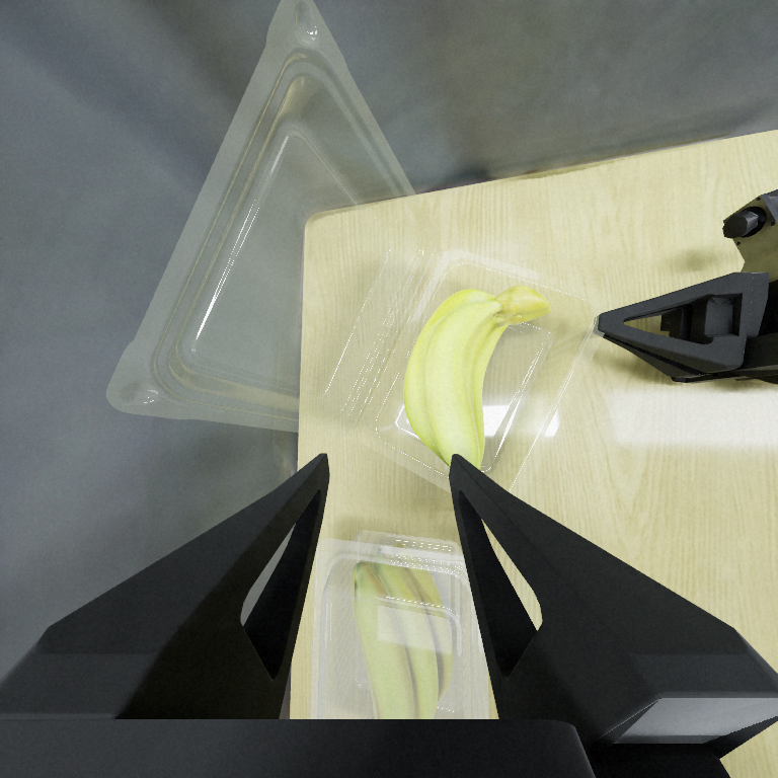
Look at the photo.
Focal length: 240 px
the clear plastic clamshell container seen at <307, 343> lateral side relative to the gripper: Left
jaw tips to the clear plastic clamshell container seen at <307, 343> forward along the gripper's pointing direction: 0.115 m
lateral and vertical gripper move to the point at <397, 120>: Right: 0.008 m; up: 0.203 m
